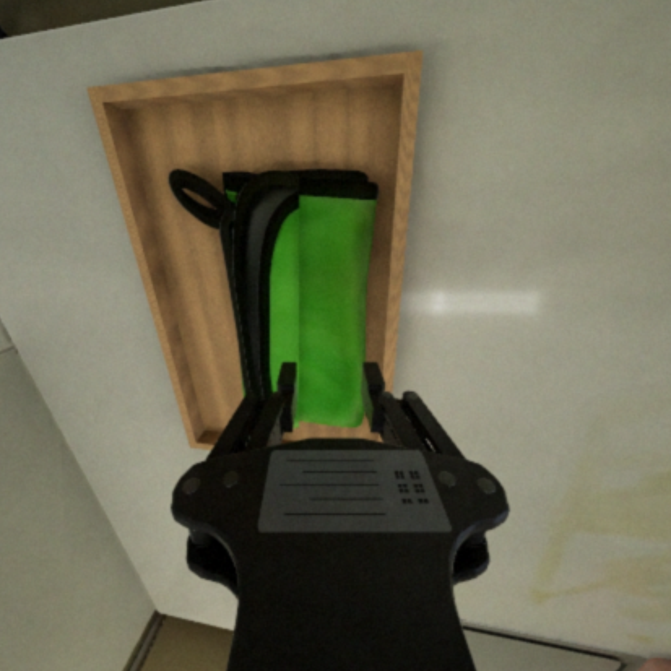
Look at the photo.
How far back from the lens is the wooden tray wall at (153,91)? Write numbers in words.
fifteen centimetres
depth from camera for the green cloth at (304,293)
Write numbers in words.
twenty-one centimetres
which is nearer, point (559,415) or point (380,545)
point (380,545)
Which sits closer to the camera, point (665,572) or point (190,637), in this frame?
point (665,572)
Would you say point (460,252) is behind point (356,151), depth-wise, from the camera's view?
yes
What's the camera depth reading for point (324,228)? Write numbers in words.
nineteen centimetres
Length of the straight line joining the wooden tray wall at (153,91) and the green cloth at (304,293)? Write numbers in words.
fifteen centimetres
